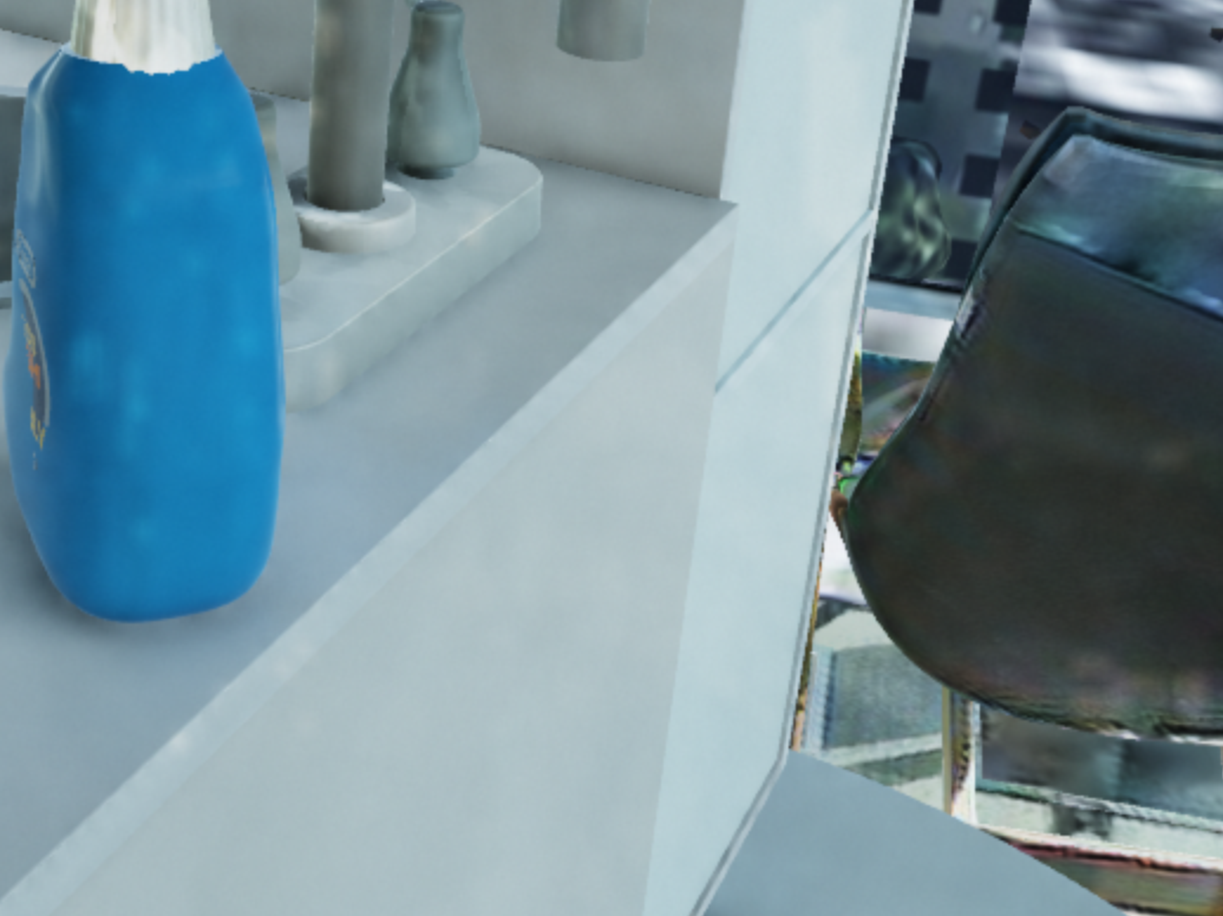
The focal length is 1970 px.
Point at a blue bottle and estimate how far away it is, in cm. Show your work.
Location: (168, 522)
Endpoints: (144, 73), (144, 622)
Apparent size = 622 - 73 = 549 px
Physical size ≈ 10.0 cm
Depth = focal length × physical size / apparent size = 1970 × 10.0 / 549 = 35.9 cm
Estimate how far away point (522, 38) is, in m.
0.609
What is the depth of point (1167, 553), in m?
1.687
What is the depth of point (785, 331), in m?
0.760
